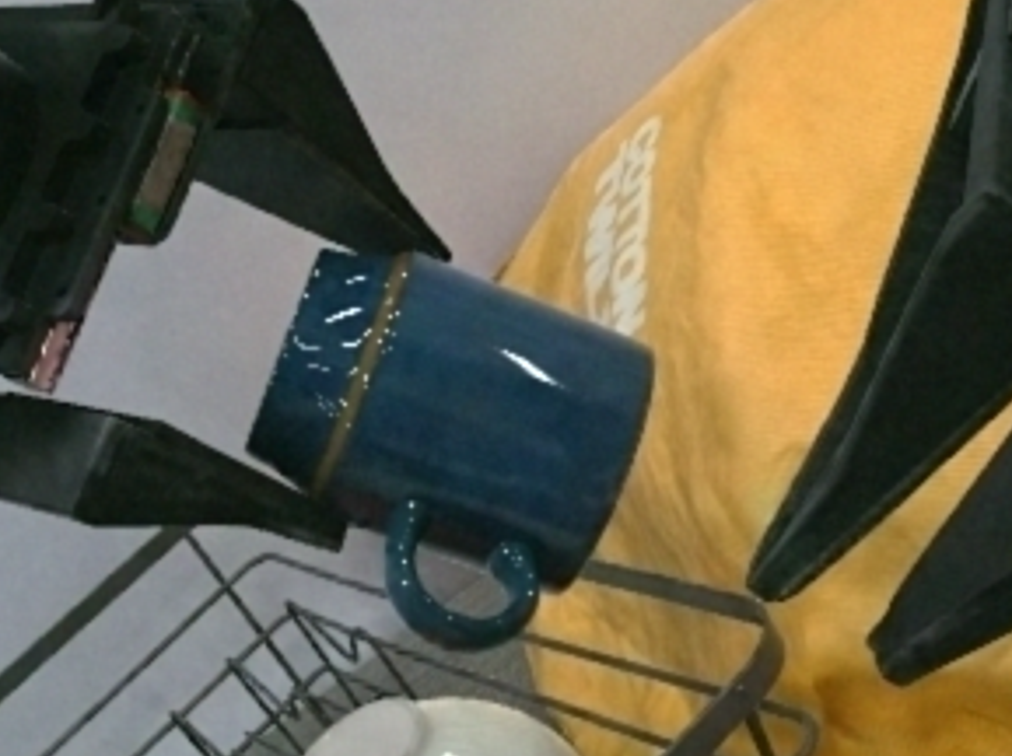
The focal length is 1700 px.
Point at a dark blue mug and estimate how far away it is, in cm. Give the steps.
Pixel: (544, 446)
Edge pixels: (266, 384), (608, 521)
Span in pixels = √((608 − 266)² + (521 − 384)²) = 368 px
Physical span ≈ 8.1 cm
Distance from the camera = focal length × physical span / span in pixels = 1700 × 8.1 / 368 = 37.4 cm
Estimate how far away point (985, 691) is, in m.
0.479
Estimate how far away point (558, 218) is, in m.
0.757
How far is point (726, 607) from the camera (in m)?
0.458
